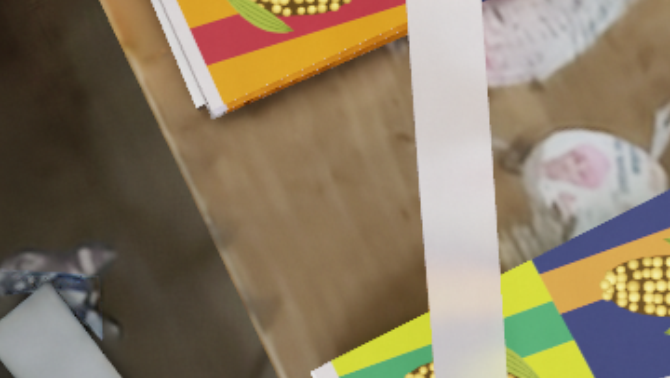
The printed sheet at pixel (466,120) has a depth from the camera of 4.0 feet.
The distance from the camera to the grey rectangular slab at pixel (51,345) comes out to 7.4 feet.
The distance separating pixel (136,289) and the grey rectangular slab at pixel (51,345) is roughly 0.3 feet.
The distance from the camera to pixel (30,21) comes out to 7.7 feet.
